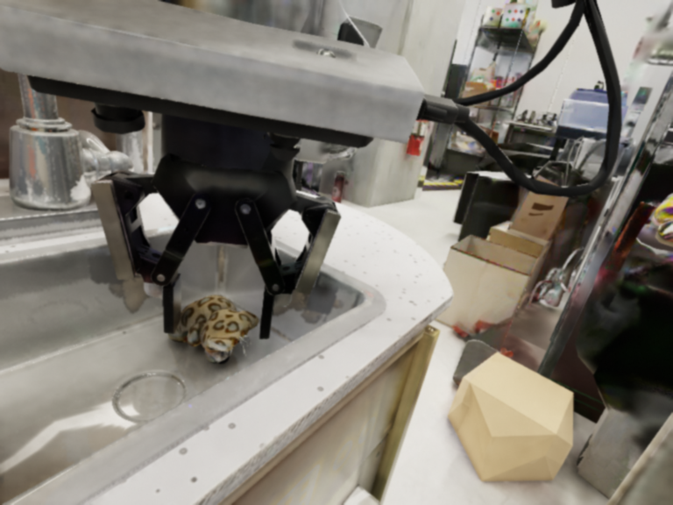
1. Estimate, in the real 3D scene, the distance from the tan polyhedron at (x=534, y=429) to pixel (x=402, y=382). Give it in cm. No need to be exact.
63 cm.
2. Estimate, in the real 3D scene, the distance from the leopard print plush toy at (x=220, y=314) to pixel (x=359, y=445). Give it in cm. No need to be exact.
13 cm.
3. Estimate, in the real 3D scene, the distance from pixel (x=180, y=96) to pixel (x=429, y=249). Give it in cm. No need to be exact.
210 cm.
4. Estimate, in the real 3D scene, the distance from pixel (x=471, y=284) to pixel (x=147, y=402). Give it in cm. No need to be exact.
121 cm.
5. farther from camera: the tan polyhedron at (x=534, y=429) than the leopard print plush toy at (x=220, y=314)? Yes or no?
Yes.
6. Seen from the camera, which is farther off, pixel (x=402, y=382) or pixel (x=318, y=91)?
Pixel (x=402, y=382).
7. Which is nearest the camera out of pixel (x=180, y=96) and pixel (x=429, y=249)?
Pixel (x=180, y=96).
